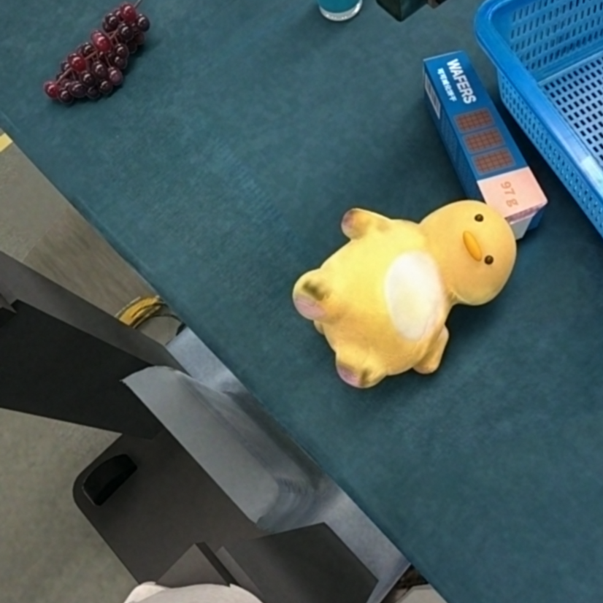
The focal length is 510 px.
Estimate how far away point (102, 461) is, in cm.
118.0
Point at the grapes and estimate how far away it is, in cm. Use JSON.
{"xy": [131, 35], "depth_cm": 62.2}
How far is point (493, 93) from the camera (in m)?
0.58
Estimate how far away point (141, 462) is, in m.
1.17
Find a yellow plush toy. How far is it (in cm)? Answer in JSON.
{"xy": [422, 269], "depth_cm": 42.1}
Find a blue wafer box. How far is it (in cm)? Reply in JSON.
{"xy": [493, 180], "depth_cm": 49.3}
